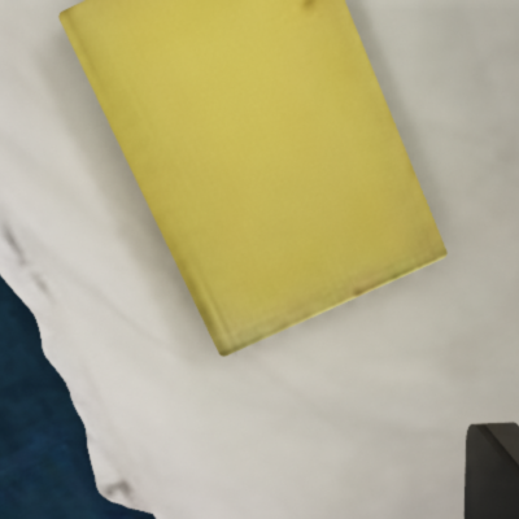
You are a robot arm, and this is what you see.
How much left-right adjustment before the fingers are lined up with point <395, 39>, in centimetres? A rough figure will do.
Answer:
6 cm to the right
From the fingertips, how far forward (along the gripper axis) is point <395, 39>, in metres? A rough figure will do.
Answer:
0.12 m
